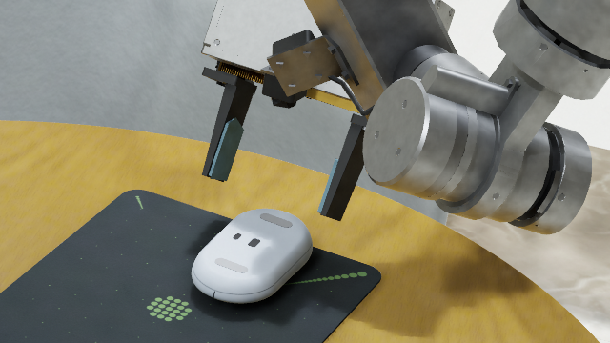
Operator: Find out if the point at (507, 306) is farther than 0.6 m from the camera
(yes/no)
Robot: Yes
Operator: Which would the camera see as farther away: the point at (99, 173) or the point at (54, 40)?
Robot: point at (54, 40)
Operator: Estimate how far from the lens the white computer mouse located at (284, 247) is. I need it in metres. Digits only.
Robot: 1.47
